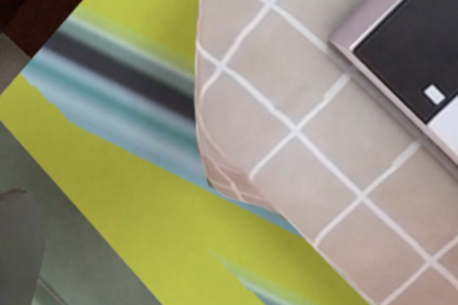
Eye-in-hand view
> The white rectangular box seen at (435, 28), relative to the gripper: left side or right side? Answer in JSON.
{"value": "right"}
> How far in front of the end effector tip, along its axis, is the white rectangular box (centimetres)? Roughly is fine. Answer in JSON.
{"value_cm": 16}
